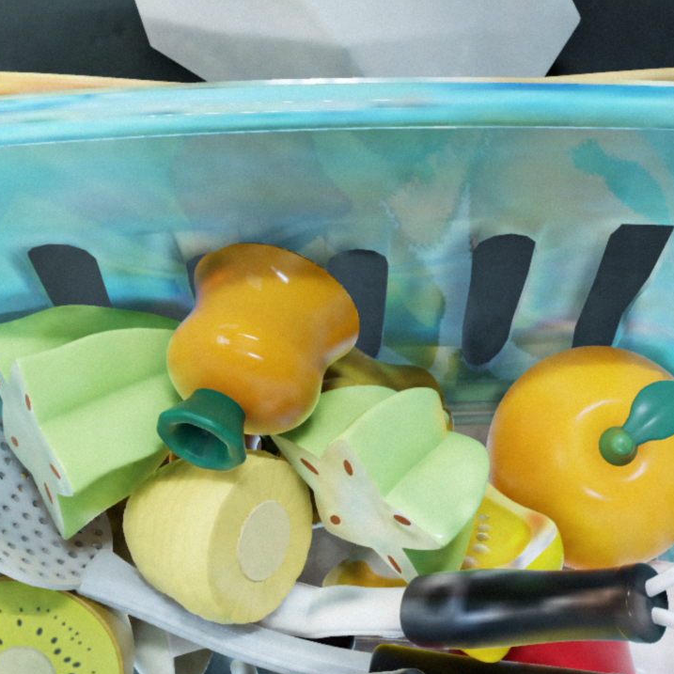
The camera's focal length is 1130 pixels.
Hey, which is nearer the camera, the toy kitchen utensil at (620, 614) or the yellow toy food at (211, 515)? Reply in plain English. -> The toy kitchen utensil, I think.
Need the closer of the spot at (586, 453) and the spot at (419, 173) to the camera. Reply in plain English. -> I'd say the spot at (419, 173).
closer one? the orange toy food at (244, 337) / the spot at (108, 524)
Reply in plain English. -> The nearer one is the orange toy food at (244, 337).
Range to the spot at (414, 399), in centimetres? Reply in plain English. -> About 24.6 cm.
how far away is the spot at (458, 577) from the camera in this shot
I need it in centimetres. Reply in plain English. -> About 24.2 cm.
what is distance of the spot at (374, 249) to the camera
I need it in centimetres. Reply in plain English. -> Estimated at 25.6 cm.
